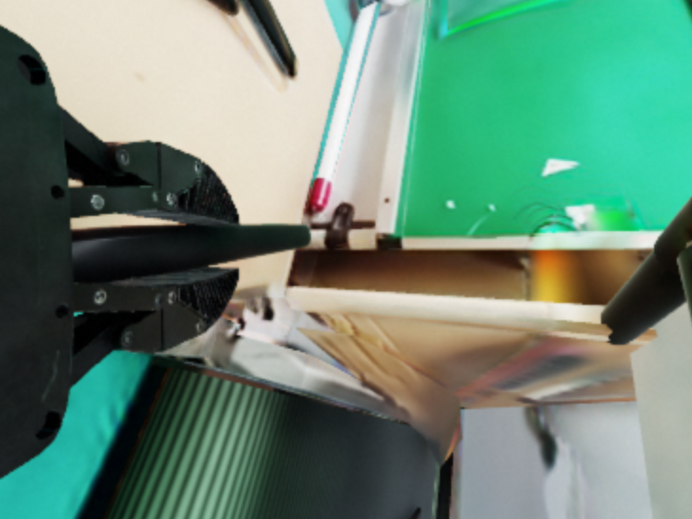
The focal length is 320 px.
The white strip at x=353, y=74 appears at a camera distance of 505 mm.
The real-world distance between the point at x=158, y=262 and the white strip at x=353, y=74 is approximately 469 mm.
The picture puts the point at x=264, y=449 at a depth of 209 mm.
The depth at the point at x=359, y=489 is 369 mm.
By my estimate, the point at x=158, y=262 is 150 mm from the camera.
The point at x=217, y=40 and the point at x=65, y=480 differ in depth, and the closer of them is the point at x=65, y=480.
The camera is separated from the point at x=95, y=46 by 188 mm.
